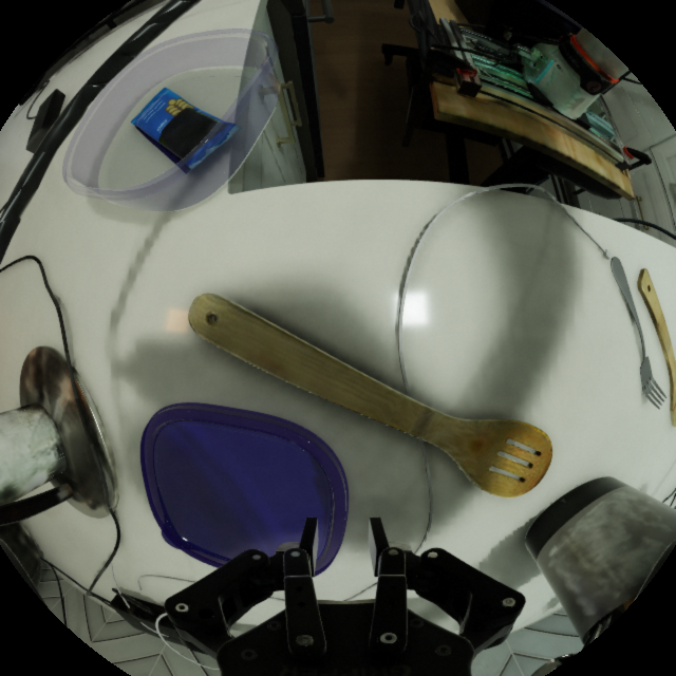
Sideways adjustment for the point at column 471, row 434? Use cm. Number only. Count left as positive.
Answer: -8.7
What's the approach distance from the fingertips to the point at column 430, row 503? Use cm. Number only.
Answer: 2.7
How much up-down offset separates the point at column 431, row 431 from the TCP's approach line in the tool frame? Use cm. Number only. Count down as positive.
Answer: -6.4
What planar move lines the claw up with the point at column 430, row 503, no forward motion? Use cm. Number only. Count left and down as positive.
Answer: [-6.6, 0.0]
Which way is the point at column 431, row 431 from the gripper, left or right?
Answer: right
